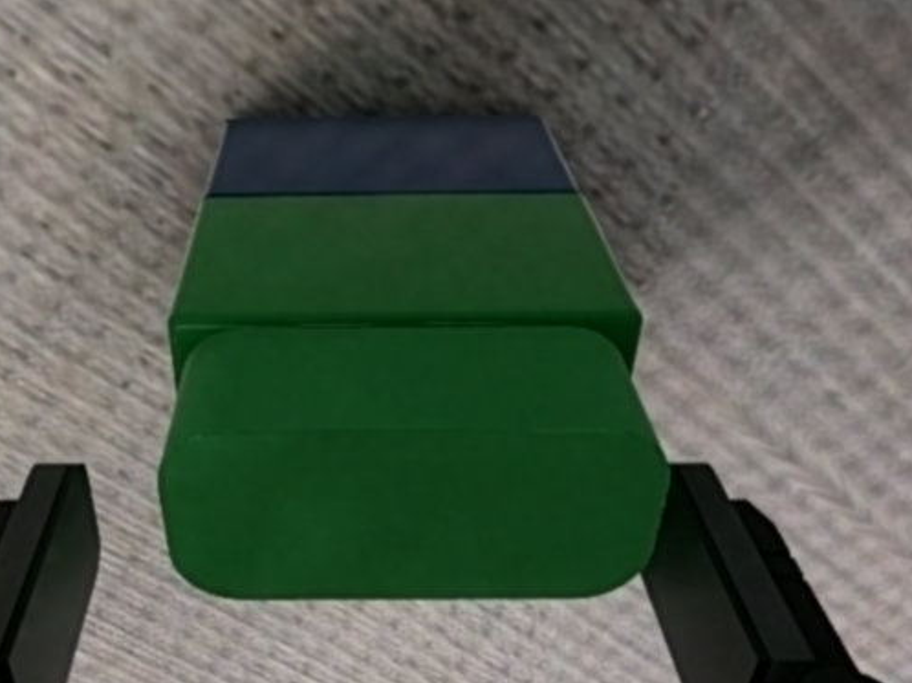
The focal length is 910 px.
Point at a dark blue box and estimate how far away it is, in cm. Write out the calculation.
Location: (427, 151)
Opposite edges: (216, 158), (560, 153)
Apparent span = √((560 − 216)² + (158 − 153)²) = 344 px
Real span ≈ 6.2 cm
Distance from the camera = focal length × real span ÷ apparent span = 910 × 6.2 ÷ 344 = 16.4 cm
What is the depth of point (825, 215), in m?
0.190
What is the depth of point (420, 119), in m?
0.178
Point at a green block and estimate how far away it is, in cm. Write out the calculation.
Location: (480, 440)
Opposite edges: (175, 397), (640, 397)
Apparent span = 640 − 175 = 465 px
Real span ≈ 5.6 cm
Distance from the camera = focal length × real span ÷ apparent span = 910 × 5.6 ÷ 465 = 11.0 cm
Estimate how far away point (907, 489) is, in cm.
23.3
